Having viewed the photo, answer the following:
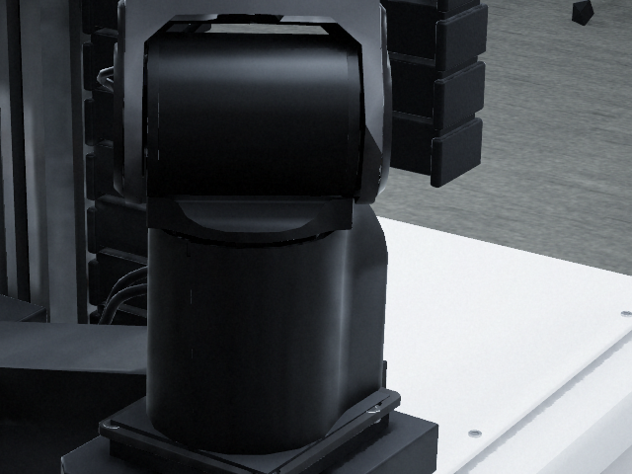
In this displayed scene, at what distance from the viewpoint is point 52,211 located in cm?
101.5

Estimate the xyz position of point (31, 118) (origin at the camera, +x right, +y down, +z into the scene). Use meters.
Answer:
(-0.137, -0.057, 0.998)

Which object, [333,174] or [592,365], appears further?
[592,365]

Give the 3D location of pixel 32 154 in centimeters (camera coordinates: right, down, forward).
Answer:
(-13.8, -4.0, 100.5)

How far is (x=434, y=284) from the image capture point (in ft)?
4.730

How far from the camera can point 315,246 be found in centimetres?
73.6

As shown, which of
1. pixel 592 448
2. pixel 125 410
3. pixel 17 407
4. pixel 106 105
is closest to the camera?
pixel 125 410

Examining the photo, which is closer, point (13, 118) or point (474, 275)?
point (13, 118)

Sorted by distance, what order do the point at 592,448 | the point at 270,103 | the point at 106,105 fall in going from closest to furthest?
the point at 270,103 → the point at 106,105 → the point at 592,448

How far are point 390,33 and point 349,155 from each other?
0.242m

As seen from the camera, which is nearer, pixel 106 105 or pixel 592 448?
pixel 106 105

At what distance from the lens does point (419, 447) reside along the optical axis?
2.648 ft

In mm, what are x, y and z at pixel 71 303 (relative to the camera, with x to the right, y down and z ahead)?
(-123, 34, 1044)

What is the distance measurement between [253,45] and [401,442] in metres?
0.173

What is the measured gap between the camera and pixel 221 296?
73.2 centimetres

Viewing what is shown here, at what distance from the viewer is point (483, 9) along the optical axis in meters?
0.961

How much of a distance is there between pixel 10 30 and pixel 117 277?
13.2cm

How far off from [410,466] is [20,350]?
226mm

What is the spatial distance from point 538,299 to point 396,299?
0.098 metres

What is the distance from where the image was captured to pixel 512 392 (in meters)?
1.282

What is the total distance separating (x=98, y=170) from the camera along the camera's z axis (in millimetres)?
1008

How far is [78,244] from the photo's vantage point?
1.047 m

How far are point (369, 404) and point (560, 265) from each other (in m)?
0.699
